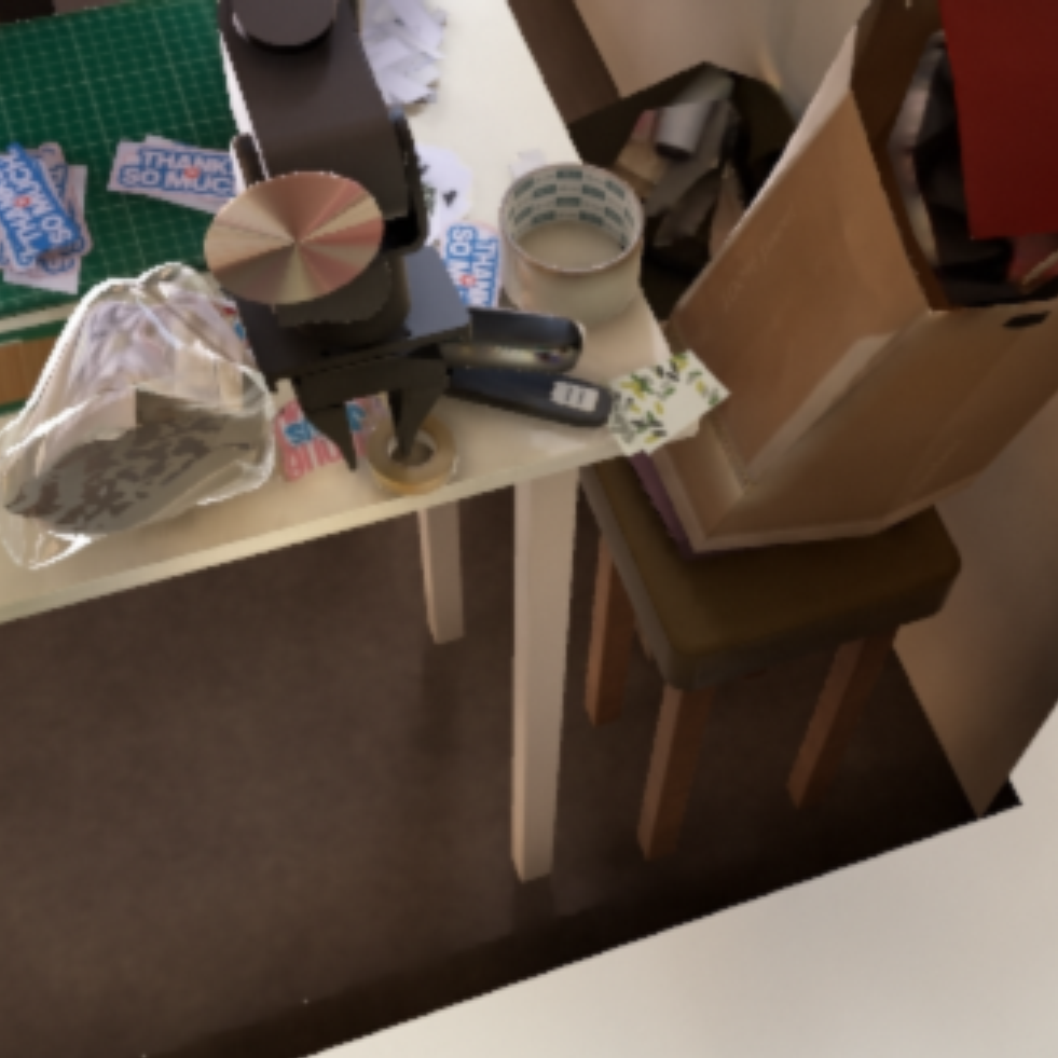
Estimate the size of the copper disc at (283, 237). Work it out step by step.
True span ≈ 7.1 cm
Opposite edges: (207, 237), (380, 237)
Span in the image = 380 − 207 = 173 px
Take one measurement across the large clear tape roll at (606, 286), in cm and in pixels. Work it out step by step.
True span ≈ 8.0 cm
Opposite edges: (498, 244), (643, 244)
Span in the image = 643 − 498 = 145 px
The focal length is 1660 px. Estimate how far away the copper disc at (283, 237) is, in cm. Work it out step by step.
Depth = focal length × true span ÷ span in the image = 1660 × 7.1 ÷ 173 = 68.1 cm
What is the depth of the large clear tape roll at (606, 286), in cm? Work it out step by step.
Depth = focal length × true span ÷ span in the image = 1660 × 8.0 ÷ 145 = 91.6 cm
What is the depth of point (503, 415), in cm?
91.2
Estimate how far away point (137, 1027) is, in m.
1.48
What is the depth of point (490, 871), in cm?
158.0
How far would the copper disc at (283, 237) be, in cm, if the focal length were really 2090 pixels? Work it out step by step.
Depth = focal length × true span ÷ span in the image = 2090 × 7.1 ÷ 173 = 85.8 cm
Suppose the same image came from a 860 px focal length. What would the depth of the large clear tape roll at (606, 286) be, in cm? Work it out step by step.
Depth = focal length × true span ÷ span in the image = 860 × 8.0 ÷ 145 = 47.4 cm
